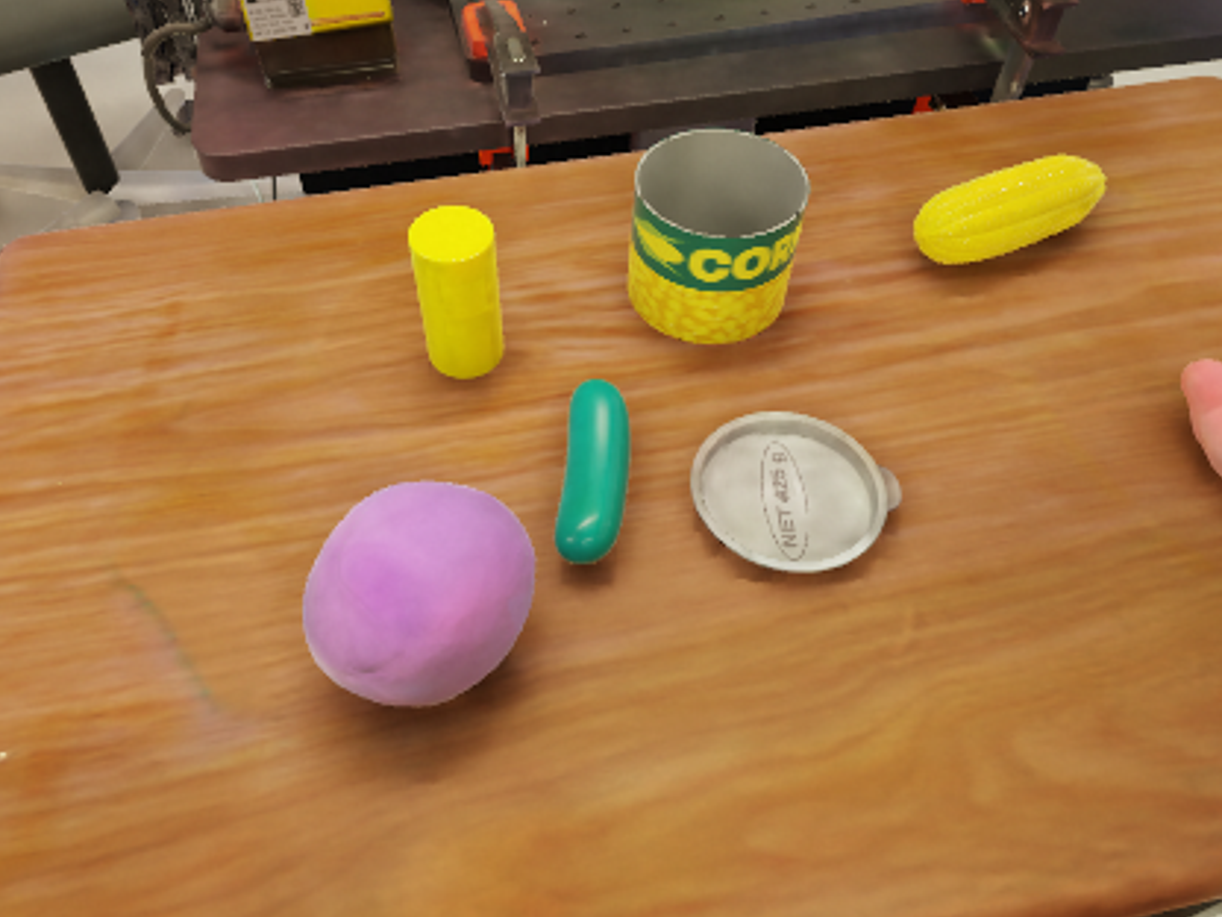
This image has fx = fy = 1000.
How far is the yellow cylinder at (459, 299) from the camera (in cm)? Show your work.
Real size ≈ 6.6 cm
Opposite edges: (446, 205), (471, 378)
Size in pixels = √((471 − 446)² + (378 − 205)²) = 175 px
Distance = focal length × real size / size in pixels = 1000 × 6.6 / 175 = 37.7 cm
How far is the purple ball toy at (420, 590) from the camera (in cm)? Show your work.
Real size ≈ 6.6 cm
Opposite edges: (367, 698), (472, 487)
Size in pixels = √((472 − 367)² + (698 − 487)²) = 236 px
Distance = focal length × real size / size in pixels = 1000 × 6.6 / 236 = 28.0 cm
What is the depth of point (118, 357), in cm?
39.7
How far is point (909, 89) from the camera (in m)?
0.532
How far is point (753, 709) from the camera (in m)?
0.302
